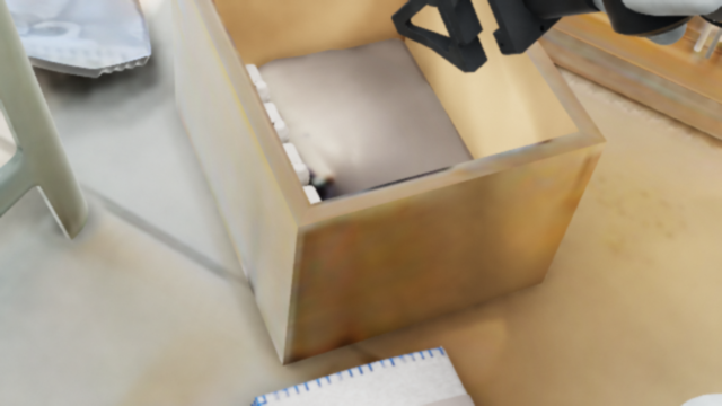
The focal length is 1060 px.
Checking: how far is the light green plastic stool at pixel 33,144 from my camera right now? approx. 83.1 cm
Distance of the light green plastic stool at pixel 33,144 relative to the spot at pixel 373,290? approx. 29.0 cm
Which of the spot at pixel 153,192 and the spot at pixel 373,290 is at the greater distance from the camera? the spot at pixel 153,192
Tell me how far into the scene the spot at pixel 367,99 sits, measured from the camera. approx. 99.3 cm
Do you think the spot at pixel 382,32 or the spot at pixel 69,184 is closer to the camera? the spot at pixel 69,184
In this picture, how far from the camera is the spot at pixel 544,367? approx. 91.4 cm
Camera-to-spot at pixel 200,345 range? approx. 89.0 cm
